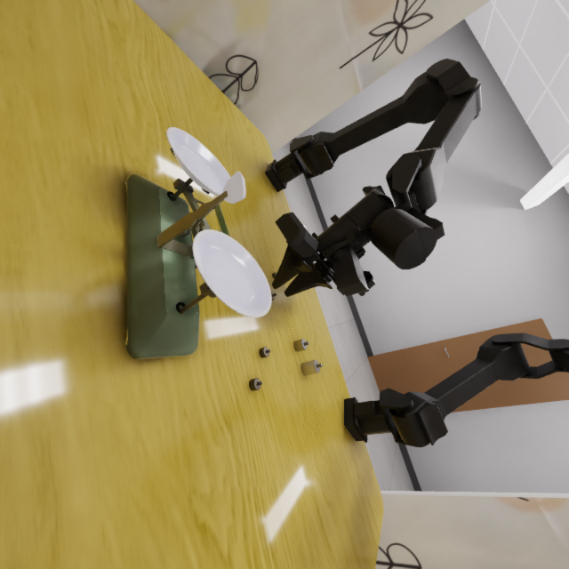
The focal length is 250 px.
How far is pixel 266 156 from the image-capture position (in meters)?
0.694

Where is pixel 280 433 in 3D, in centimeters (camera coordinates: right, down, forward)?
(-0.5, 20.1, 33.6)

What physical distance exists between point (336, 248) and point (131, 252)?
9.72 inches

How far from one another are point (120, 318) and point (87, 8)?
39.7 centimetres

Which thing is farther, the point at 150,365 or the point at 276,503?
the point at 276,503

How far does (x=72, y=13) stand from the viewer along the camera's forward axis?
28.5 centimetres

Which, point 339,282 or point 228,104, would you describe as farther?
point 228,104

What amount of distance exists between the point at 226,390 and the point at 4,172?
0.868 ft

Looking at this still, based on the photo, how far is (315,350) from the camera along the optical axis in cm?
52.0

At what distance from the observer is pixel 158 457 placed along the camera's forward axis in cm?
20.0

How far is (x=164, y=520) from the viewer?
189 millimetres

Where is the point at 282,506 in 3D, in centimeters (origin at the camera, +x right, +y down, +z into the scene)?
(-0.3, 26.2, 29.3)

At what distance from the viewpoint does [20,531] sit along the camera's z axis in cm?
13.2

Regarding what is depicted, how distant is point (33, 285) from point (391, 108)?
1.951ft

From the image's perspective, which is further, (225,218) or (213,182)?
(225,218)

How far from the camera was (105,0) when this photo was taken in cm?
34.2

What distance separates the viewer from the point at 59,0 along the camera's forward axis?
0.275 meters
